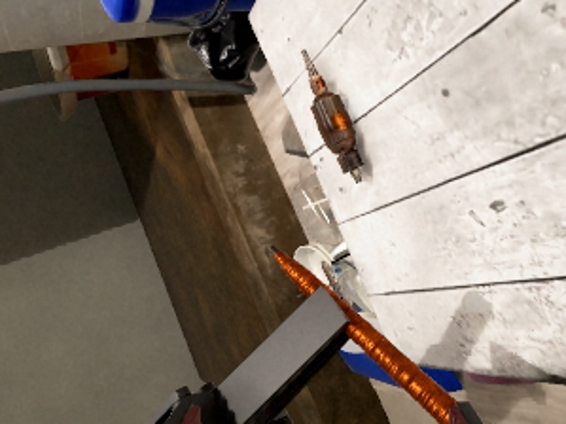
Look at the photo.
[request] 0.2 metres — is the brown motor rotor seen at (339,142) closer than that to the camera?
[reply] no
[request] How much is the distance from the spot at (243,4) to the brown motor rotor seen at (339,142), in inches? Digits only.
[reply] 21.6
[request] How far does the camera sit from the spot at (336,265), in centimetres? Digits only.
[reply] 96.7
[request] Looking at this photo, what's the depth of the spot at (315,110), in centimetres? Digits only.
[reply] 42.7
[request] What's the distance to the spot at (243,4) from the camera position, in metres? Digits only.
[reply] 0.827
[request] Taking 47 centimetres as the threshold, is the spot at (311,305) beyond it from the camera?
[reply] no
